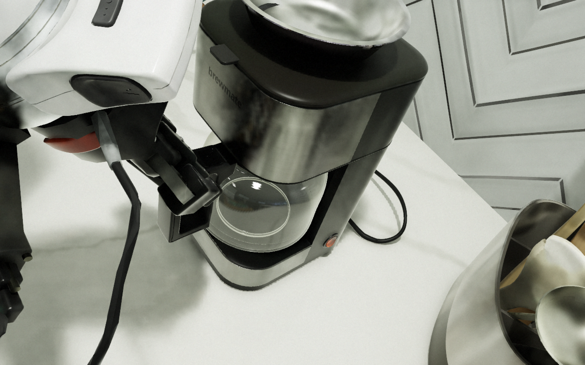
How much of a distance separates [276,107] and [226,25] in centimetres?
8.3

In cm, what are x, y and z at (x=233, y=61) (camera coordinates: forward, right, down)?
(30.6, -4.0, -8.3)

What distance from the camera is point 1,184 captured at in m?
0.22

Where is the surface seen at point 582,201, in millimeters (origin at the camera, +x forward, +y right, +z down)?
(553, 357, 24)

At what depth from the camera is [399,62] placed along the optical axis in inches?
14.10

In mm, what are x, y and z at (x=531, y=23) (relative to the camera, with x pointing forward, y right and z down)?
(546, 290, -194)

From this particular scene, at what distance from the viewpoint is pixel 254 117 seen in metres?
0.32

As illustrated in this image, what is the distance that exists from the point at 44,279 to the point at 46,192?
0.11m

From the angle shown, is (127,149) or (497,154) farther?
(497,154)

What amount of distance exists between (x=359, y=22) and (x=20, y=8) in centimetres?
26.7

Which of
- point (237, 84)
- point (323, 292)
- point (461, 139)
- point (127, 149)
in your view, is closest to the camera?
point (127, 149)

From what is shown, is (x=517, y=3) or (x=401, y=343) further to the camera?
(x=517, y=3)

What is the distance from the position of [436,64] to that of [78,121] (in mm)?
566

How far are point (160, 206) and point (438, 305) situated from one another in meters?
0.33

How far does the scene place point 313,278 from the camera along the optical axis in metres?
0.50

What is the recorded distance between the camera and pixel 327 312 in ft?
1.57

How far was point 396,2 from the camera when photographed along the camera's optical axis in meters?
0.35

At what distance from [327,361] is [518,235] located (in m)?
0.27

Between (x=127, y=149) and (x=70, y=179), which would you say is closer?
(x=127, y=149)

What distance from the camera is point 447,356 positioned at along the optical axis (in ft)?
1.40

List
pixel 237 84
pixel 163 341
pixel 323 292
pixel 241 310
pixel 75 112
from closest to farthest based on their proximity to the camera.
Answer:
pixel 75 112
pixel 237 84
pixel 163 341
pixel 241 310
pixel 323 292

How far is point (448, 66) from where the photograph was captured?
25.83 inches

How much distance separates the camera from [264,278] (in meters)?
0.46
